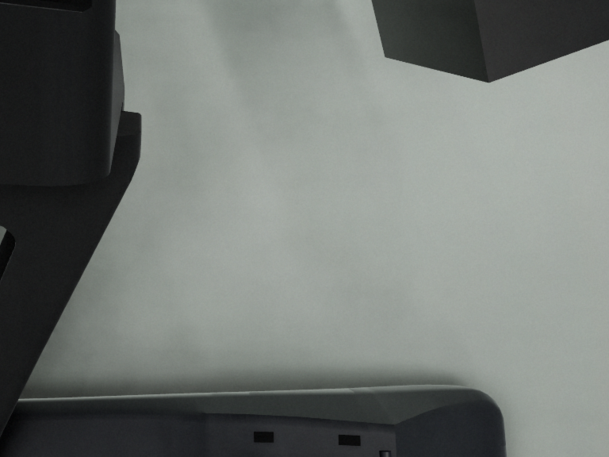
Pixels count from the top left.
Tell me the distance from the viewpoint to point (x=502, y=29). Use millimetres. 90 millimetres
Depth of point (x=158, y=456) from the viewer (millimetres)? 124 millimetres
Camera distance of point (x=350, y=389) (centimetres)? 14.4 centimetres
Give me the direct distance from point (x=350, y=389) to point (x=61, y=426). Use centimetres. 6.0 centimetres
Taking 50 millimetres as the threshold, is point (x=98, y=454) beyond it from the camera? yes
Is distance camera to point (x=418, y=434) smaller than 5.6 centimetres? no
